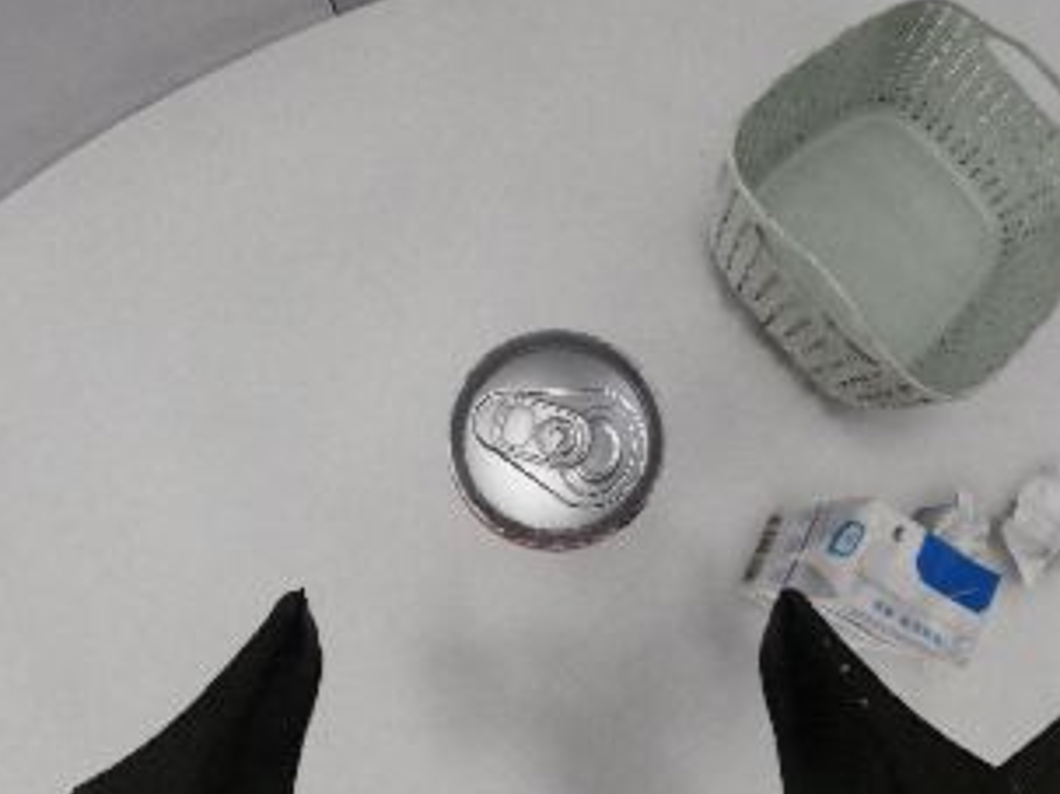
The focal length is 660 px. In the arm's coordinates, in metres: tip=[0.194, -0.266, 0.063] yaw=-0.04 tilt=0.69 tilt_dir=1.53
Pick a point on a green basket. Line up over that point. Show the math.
Green basket: at (795, 180)
Going straight down, the gripper lands at: (536, 575)
Offset right in the image: about 0.141 m
Offset up in the image: about 0.205 m
Image right, in the arm's axes = (cos(yaw), sin(yaw)) = (cos(-0.04), sin(-0.04)) = (0.999, -0.040)
Image up, in the arm's axes = (-sin(yaw), cos(yaw)) = (0.040, 0.999)
Move = offset right * image right + offset up * image up = 0.141 * (0.999, -0.040) + 0.205 * (0.040, 0.999) = (0.149, 0.199) m
Target = tip + move = (0.194, -0.266) + (0.149, 0.199) = (0.343, -0.067) m
Distance to move = sqrt(0.149^2 + 0.199^2) = 0.249 m
Lined up before moving (within 0.02 m)? 0.249 >= 0.02, so no
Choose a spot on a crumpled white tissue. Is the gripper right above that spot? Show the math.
Crumpled white tissue: at (1044, 526)
Going straight down, the gripper lands at: (536, 575)
Offset right in the image: about 0.273 m
Offset up in the image: about 0.014 m
Image right, in the arm's axes = (cos(yaw), sin(yaw)) = (cos(-0.04), sin(-0.04)) = (0.999, -0.040)
Image up, in the arm's axes = (-sin(yaw), cos(yaw)) = (0.040, 0.999)
Move = offset right * image right + offset up * image up = 0.273 * (0.999, -0.040) + 0.014 * (0.040, 0.999) = (0.273, 0.003) m
Target = tip + move = (0.194, -0.266) + (0.273, 0.003) = (0.467, -0.263) m
Distance to move = sqrt(0.273^2 + 0.003^2) = 0.273 m
Lined up (within 0.02 m)? 0.273 >= 0.02, so no
